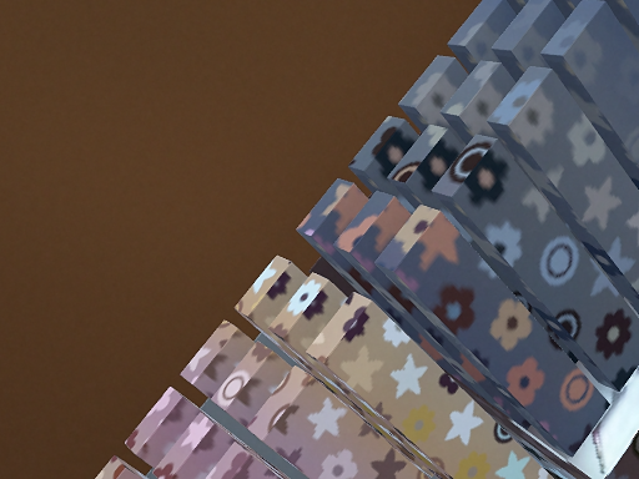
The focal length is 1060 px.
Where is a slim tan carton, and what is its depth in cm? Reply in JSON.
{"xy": [419, 414], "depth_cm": 40.9}
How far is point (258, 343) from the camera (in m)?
0.412
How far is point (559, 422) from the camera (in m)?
0.446
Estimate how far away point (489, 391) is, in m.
0.463
